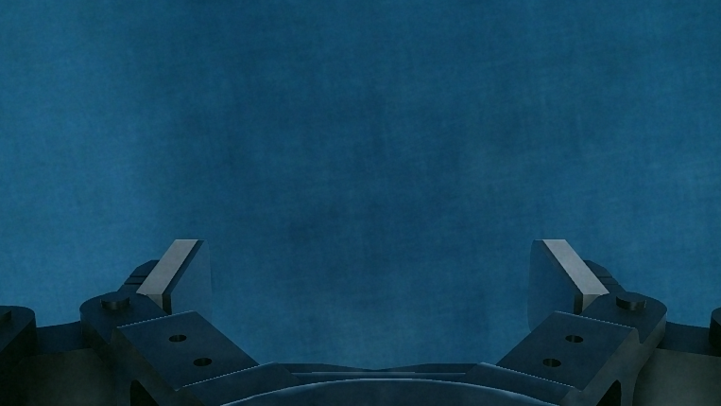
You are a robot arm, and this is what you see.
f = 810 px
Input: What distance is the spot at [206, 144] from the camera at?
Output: 9.5 inches
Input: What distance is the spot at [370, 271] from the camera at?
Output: 9.7 inches
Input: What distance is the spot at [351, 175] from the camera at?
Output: 9.6 inches
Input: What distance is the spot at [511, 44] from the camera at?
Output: 9.3 inches
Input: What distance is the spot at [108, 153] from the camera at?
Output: 9.5 inches
